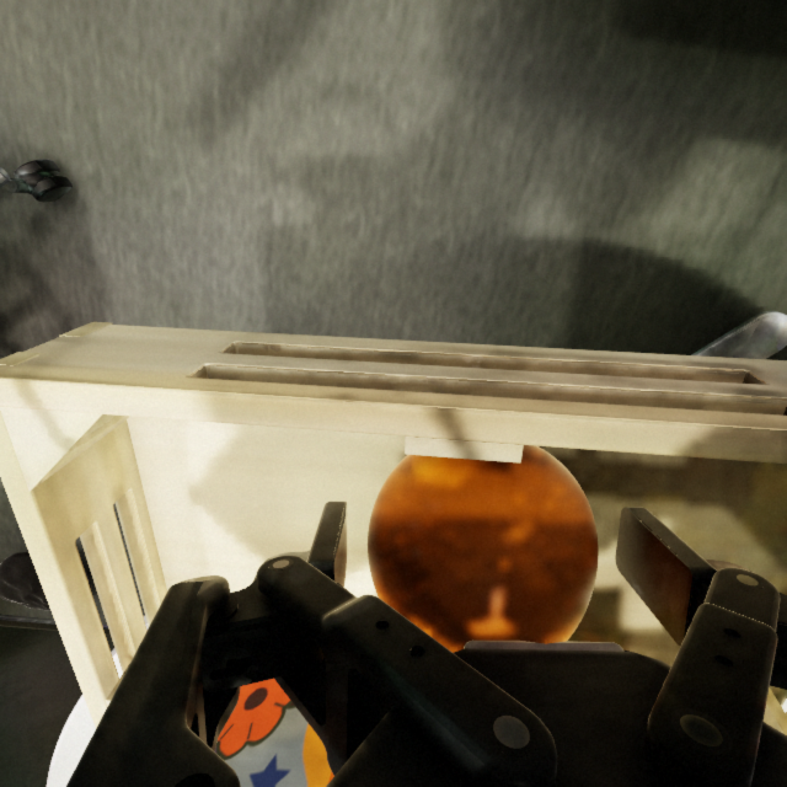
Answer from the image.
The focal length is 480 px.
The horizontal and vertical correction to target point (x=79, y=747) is 9 inches to the left and 8 inches down.
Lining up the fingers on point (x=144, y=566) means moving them 5 inches to the left and 2 inches down.
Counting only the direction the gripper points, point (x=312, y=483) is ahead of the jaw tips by 1 inch.
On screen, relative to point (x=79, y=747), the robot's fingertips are higher.
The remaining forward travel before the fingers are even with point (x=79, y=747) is 4 inches.
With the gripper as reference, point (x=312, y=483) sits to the left.
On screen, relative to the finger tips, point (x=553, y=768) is lower.
